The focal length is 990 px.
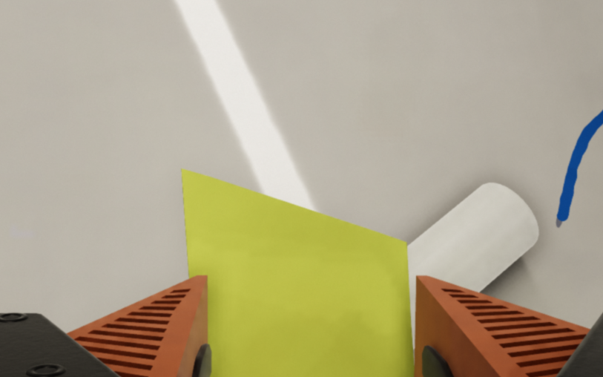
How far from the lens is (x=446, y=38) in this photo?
25.9 cm

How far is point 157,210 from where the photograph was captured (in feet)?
0.76

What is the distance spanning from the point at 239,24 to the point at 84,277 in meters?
0.08

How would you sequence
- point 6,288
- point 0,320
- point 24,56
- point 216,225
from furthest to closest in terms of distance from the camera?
1. point 24,56
2. point 6,288
3. point 216,225
4. point 0,320

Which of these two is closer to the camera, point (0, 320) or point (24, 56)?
point (0, 320)

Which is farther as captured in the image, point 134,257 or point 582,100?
point 582,100

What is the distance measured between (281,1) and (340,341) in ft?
0.45

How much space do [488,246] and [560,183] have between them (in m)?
0.04

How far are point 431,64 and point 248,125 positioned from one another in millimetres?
50

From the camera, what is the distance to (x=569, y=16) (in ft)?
0.87

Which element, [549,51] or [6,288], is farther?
[549,51]

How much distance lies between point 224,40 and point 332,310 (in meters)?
0.12

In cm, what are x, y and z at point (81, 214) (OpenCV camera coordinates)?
(-5.2, 0.6, 23.1)

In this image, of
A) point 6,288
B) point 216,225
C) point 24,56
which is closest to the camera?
point 216,225

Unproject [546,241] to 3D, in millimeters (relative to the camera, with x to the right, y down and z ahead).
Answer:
(57, 12, 234)

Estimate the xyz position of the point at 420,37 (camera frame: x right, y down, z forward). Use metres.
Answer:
(0.031, -0.039, 0.259)

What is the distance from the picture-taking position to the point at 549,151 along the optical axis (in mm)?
245

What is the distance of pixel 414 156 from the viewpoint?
0.24m

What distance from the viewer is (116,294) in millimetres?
222

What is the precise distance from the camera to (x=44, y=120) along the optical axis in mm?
242

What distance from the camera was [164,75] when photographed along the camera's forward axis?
250 mm

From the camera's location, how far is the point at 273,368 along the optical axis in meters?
0.15

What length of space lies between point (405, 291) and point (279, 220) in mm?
22
